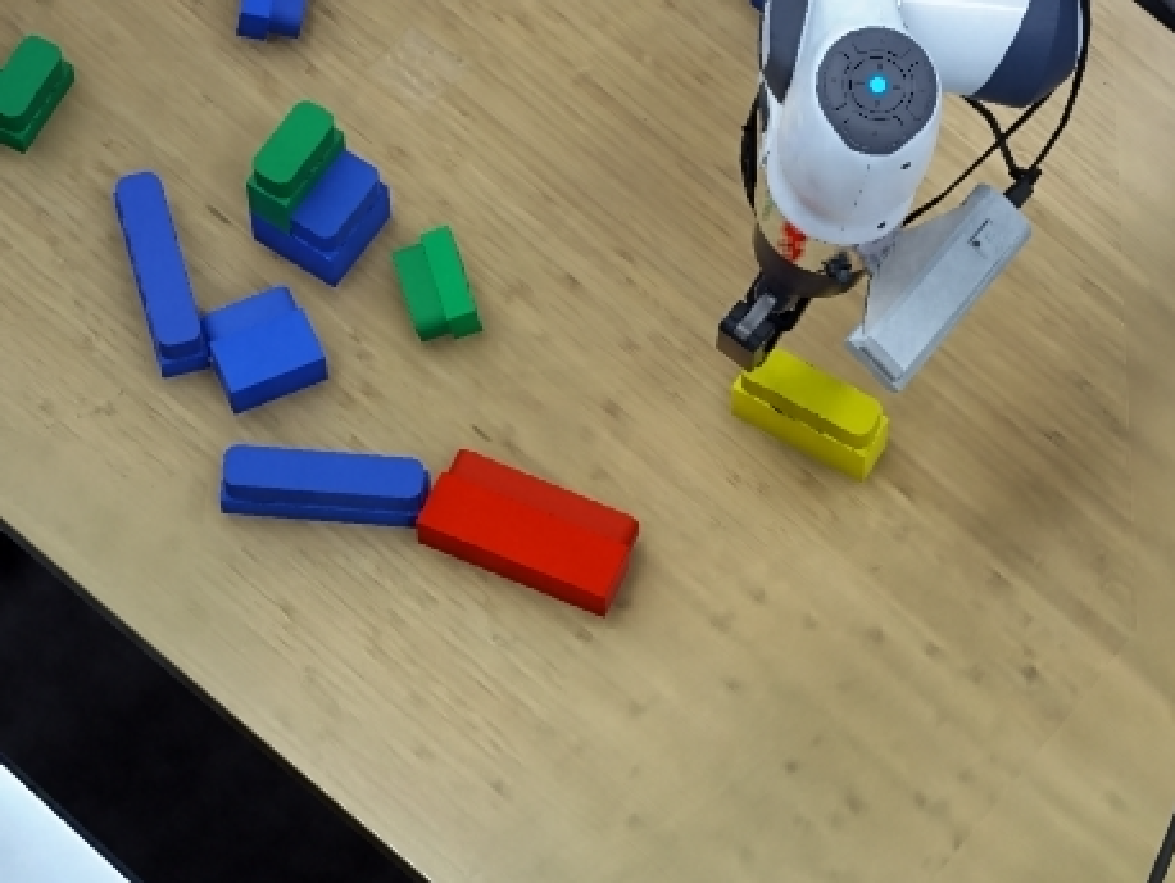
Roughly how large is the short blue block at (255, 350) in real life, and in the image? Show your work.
Physical span ≈ 6.6 cm
Edges: (213, 367), (312, 329)
Span in the image = √((312 − 213)² + (367 − 329)²) = 106 px
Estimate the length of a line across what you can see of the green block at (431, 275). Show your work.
Physical span ≈ 6.2 cm
Edges: (420, 241), (451, 333)
Span in the image = √((451 − 420)² + (333 − 241)²) = 97 px
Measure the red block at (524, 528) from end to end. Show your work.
Physical span ≈ 13.2 cm
Edges: (431, 491), (628, 571)
Span in the image = √((628 − 431)² + (571 − 491)²) = 213 px
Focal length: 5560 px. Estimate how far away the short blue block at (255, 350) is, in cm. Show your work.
Depth = focal length × physical span ÷ span in the image = 5560 × 6.6 ÷ 106 = 346.2 cm
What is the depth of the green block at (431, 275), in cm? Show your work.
Depth = focal length × physical span ÷ span in the image = 5560 × 6.2 ÷ 97 = 355.4 cm
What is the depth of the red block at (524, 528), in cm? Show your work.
Depth = focal length × physical span ÷ span in the image = 5560 × 13.2 ÷ 213 = 344.6 cm
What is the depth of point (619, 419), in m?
3.500
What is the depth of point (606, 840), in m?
3.391
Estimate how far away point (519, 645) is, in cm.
343.7
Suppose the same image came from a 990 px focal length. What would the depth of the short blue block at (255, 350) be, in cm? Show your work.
Depth = focal length × physical span ÷ span in the image = 990 × 6.6 ÷ 106 = 61.6 cm
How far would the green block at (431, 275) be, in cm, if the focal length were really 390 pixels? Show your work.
Depth = focal length × physical span ÷ span in the image = 390 × 6.2 ÷ 97 = 24.9 cm
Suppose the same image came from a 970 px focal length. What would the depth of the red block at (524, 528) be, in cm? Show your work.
Depth = focal length × physical span ÷ span in the image = 970 × 13.2 ÷ 213 = 60.1 cm
